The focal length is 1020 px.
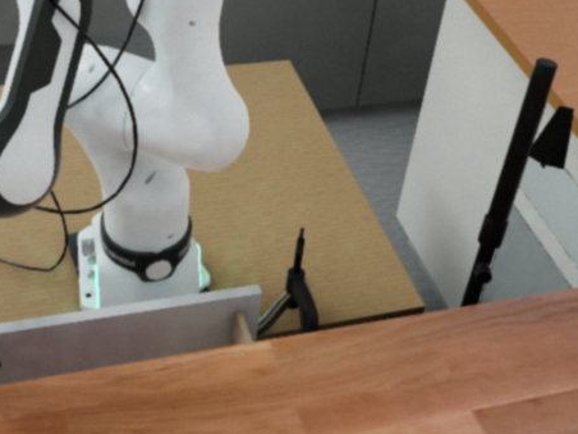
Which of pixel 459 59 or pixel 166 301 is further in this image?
pixel 459 59

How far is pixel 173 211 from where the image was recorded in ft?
4.24

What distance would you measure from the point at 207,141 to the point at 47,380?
0.32 m

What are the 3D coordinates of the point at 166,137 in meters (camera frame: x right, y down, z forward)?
(-0.140, -0.091, 1.170)

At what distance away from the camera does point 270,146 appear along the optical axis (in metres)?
1.74

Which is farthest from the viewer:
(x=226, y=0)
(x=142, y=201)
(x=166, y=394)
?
(x=226, y=0)

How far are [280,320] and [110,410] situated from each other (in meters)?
0.38

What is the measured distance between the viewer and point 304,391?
1.17m

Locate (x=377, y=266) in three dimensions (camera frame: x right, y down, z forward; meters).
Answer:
(0.136, 0.076, 1.549)

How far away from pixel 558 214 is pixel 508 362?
0.58 m

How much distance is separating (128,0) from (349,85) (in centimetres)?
164.8

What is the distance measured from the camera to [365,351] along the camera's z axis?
1.22 metres

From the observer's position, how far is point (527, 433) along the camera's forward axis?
3.783 feet

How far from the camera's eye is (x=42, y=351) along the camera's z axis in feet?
4.18

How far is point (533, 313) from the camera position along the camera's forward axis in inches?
51.07

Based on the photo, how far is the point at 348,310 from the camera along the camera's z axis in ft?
4.84

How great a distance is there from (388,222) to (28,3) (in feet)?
5.48

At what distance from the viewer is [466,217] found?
6.807 feet

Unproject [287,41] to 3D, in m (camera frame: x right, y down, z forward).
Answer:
(-0.005, -0.450, 2.611)

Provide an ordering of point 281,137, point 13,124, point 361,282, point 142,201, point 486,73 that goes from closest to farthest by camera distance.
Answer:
point 13,124
point 142,201
point 361,282
point 281,137
point 486,73

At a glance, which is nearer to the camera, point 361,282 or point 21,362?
point 21,362

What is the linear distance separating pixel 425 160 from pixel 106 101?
3.810ft
